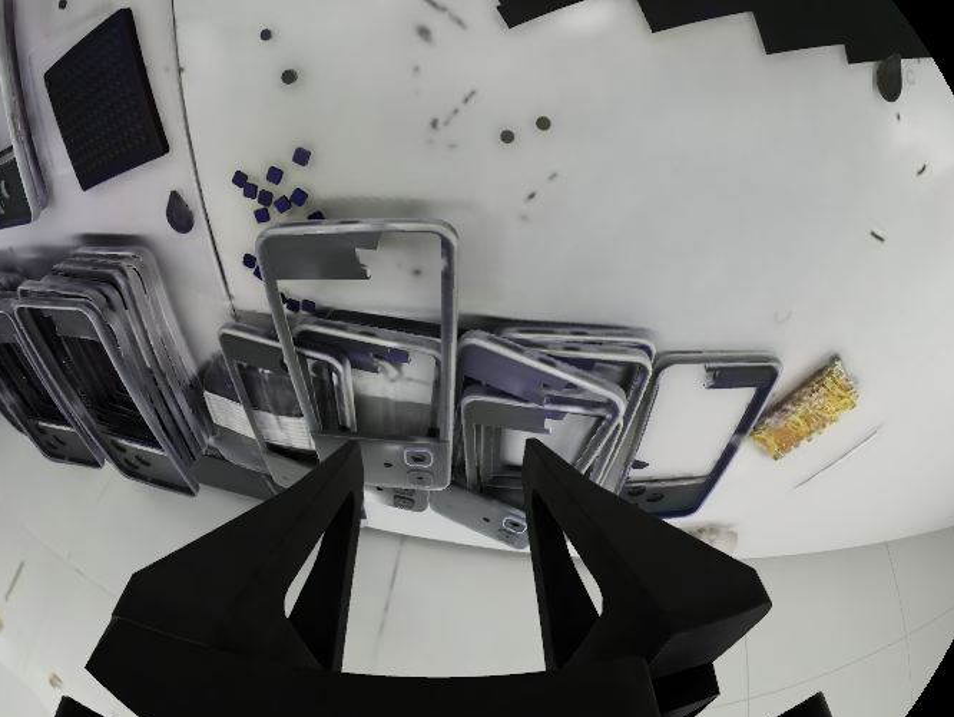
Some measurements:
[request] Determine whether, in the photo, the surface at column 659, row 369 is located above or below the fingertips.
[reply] above
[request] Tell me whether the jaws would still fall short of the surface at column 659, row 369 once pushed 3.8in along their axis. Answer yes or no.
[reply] no
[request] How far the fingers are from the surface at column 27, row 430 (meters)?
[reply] 0.383
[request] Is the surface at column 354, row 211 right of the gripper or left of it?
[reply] left
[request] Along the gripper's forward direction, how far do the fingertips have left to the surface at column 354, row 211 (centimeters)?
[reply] 8.8
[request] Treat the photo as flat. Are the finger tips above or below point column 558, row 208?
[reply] below
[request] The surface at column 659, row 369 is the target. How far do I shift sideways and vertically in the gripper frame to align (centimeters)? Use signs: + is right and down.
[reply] [11.1, 1.1]
